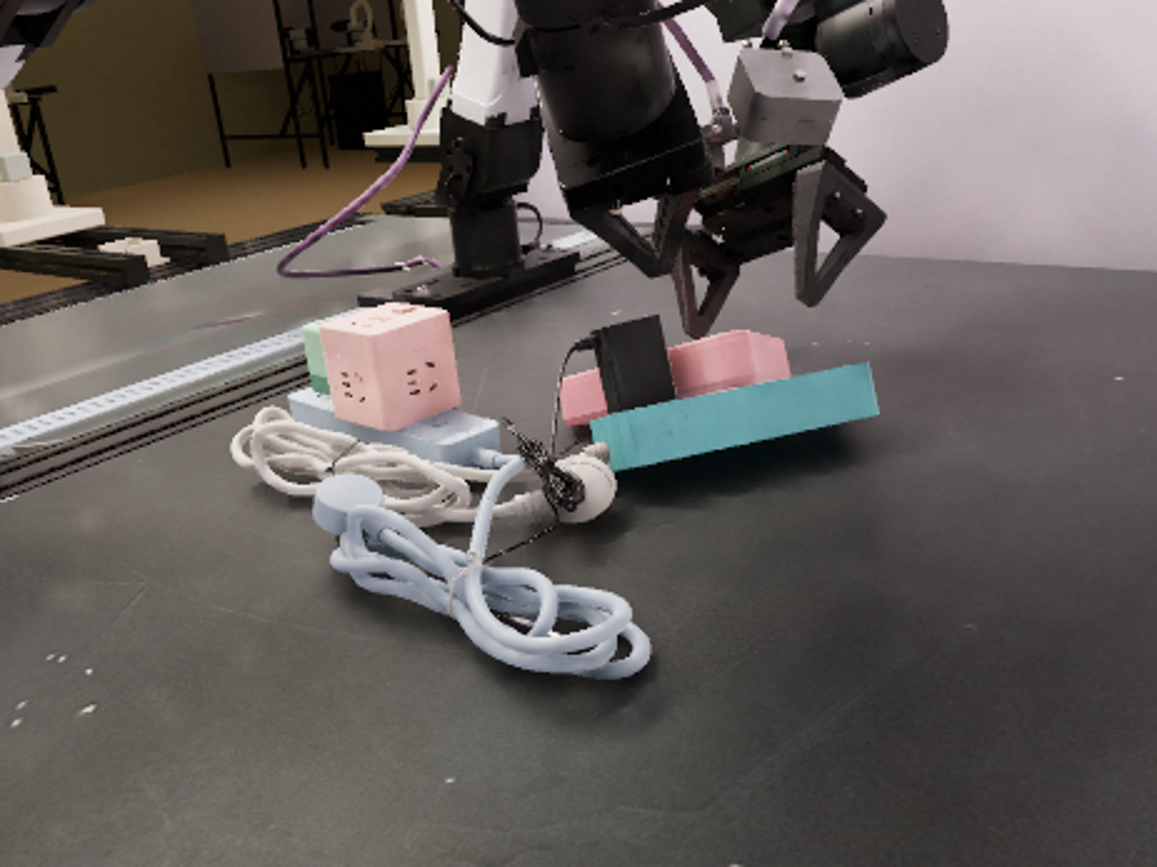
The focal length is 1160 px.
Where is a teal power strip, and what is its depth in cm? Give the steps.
Pixel: (638, 440)
Opposite edges: (582, 449), (874, 389)
Span in the image = sqrt((874 - 582)^2 + (449 - 389)^2) = 298 px
Physical span ≈ 16.9 cm
Depth = focal length * physical span / span in the image = 1160 * 16.9 / 298 = 65.8 cm
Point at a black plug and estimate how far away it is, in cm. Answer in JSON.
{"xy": [623, 373], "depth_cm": 64.1}
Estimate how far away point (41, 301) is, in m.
1.316
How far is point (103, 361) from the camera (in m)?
1.021
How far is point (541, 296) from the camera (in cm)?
107.6
